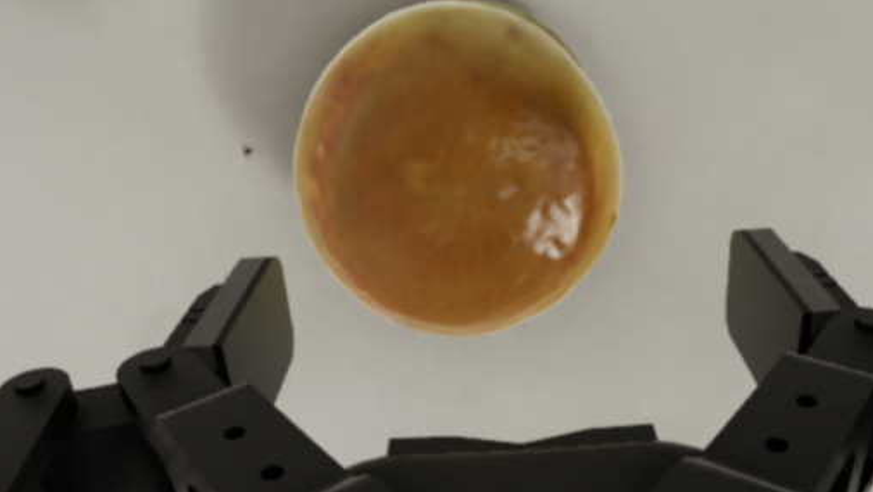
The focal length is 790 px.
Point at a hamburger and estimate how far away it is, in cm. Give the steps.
Location: (442, 227)
Opposite edges: (366, 27), (544, 312)
Size in the image = sqrt((544 - 366)**2 + (312 - 27)**2) = 336 px
Actual size ~ 8.2 cm
Distance = focal length * actual size / size in the image = 790 * 8.2 / 336 = 19.3 cm
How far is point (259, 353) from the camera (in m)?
0.13
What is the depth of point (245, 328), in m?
0.12
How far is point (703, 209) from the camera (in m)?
0.25
